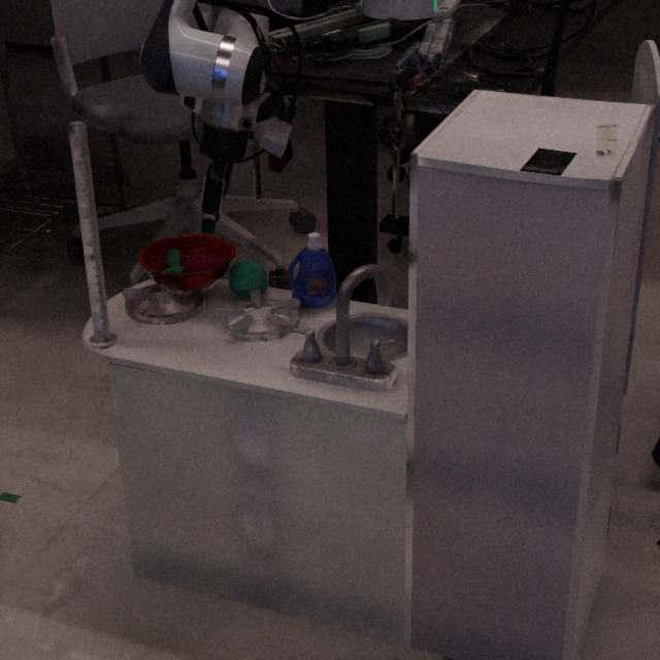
Question: Could you estimate how far the blue bottle at <316, 274> is from the camera in m? Just the number.
Answer: 1.85

Question: Tell me the distance from the camera to the green rounded toy at <257, 276>. (Unit: m) Just the number.
Answer: 1.89

Question: Which is at less depth: the red bowl at <191, 244> or the toy tap knob at <307, 356>?
Answer: toy tap knob

Question: How far apart are the red bowl at <191, 244> and pixel <401, 418> in real space, point to point in m? Just the number.
Answer: 0.56

